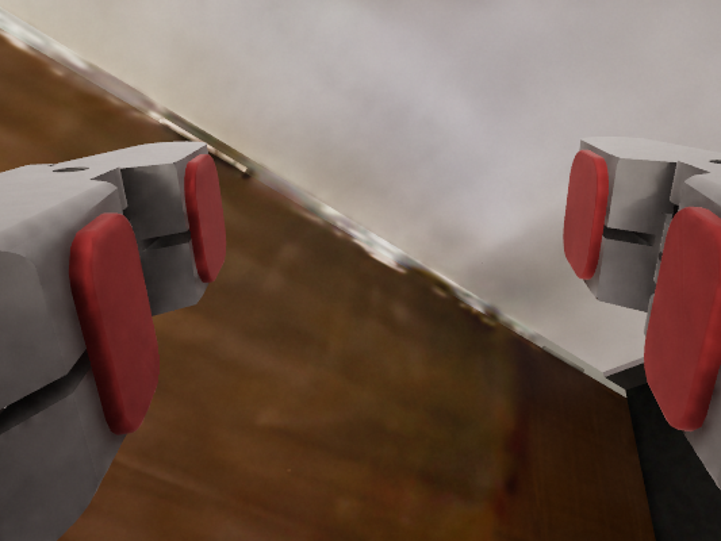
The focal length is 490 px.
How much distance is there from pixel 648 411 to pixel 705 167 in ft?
3.772

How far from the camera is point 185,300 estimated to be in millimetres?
120

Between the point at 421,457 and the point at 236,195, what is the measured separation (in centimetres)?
44.7

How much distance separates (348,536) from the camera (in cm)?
56.5

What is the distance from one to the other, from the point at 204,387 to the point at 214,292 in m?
0.118

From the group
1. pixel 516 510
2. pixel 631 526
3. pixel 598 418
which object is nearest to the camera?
pixel 516 510

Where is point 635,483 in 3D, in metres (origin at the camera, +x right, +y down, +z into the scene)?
(0.546, 0.424, 0.945)

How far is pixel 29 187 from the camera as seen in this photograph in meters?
0.079

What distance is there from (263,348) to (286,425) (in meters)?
0.097

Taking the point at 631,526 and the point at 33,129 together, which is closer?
the point at 33,129

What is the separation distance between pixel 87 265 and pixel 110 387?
1.7 centimetres

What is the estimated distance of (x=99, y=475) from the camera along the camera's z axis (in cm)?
6.6

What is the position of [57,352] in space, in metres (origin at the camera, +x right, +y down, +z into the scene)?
(-0.035, 0.009, 0.059)

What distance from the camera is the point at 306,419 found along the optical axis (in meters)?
0.602

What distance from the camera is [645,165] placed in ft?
0.330

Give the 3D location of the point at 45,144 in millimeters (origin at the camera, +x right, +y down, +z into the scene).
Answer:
(-355, -143, 575)

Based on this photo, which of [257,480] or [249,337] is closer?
[257,480]

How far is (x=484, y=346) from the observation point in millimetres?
866

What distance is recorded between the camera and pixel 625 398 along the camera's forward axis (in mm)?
1075

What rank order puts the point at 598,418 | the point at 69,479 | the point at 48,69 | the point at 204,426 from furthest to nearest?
the point at 598,418 > the point at 48,69 > the point at 204,426 > the point at 69,479

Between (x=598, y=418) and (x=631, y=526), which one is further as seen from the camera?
(x=598, y=418)

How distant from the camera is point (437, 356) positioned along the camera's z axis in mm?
785

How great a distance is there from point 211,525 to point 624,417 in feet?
2.963
